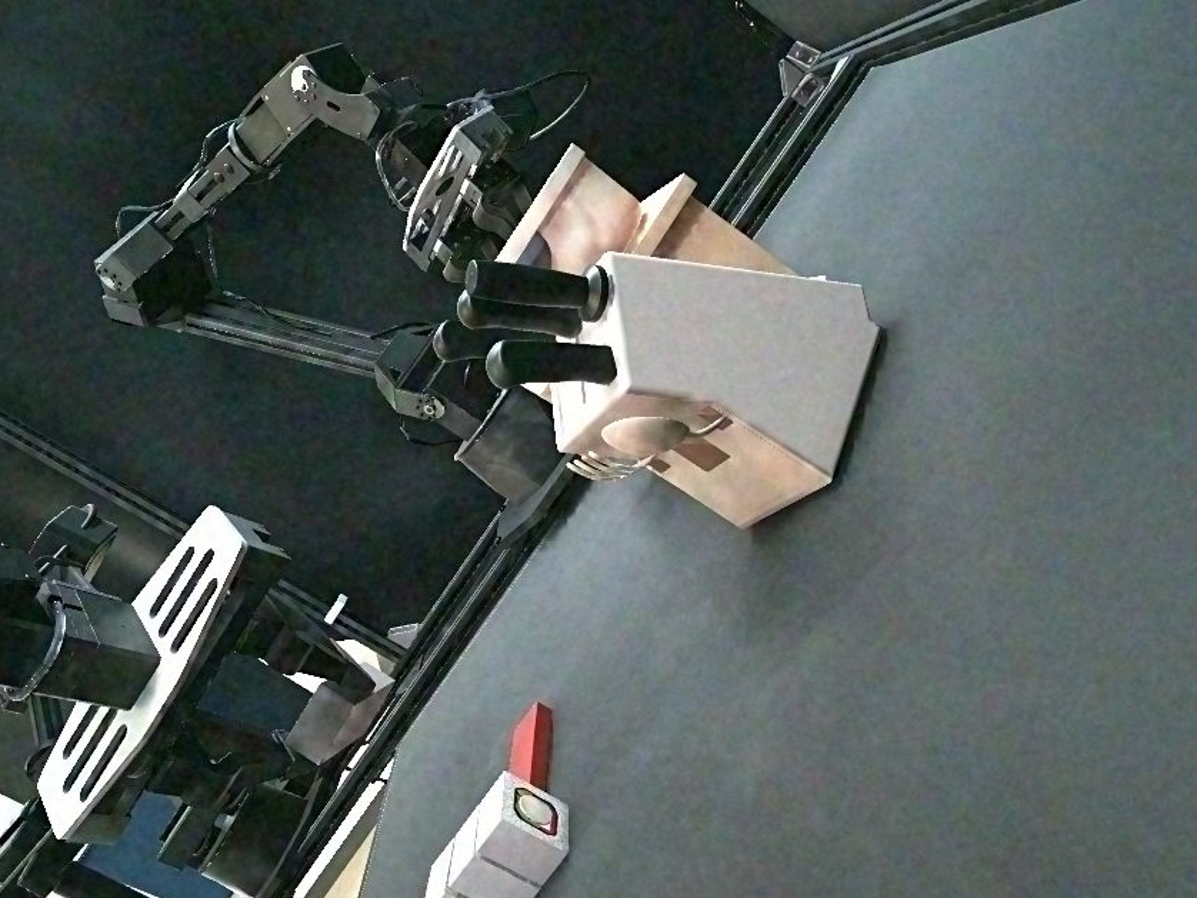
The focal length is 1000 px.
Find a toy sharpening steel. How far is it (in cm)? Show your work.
Pixel: (560, 286)
Edge pixels: (465, 288), (608, 294)
Span in the image = √((608 − 465)² + (294 − 288)²) = 143 px
Real span ≈ 5.7 cm
Distance = focal length × real span / span in the image = 1000 × 5.7 / 143 = 39.9 cm
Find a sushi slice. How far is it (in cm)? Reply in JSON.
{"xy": [477, 873], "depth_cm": 45.1}
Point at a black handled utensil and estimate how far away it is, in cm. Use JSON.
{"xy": [562, 361], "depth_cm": 38.2}
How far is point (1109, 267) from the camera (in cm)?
34.0
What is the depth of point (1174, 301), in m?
0.30
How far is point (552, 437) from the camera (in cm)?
87.6
